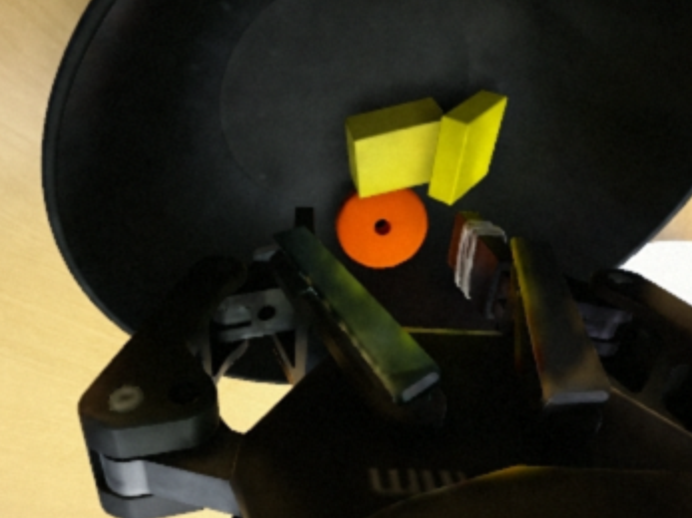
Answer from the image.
<question>camera to the yellow block near (399,156) distance pls
Answer in cm.</question>
<answer>17</answer>
<question>camera to the orange disc near (389,254) distance pls
Answer in cm.</question>
<answer>19</answer>
<question>camera to the spot at (649,48) distance pls
Answer in cm.</question>
<answer>13</answer>
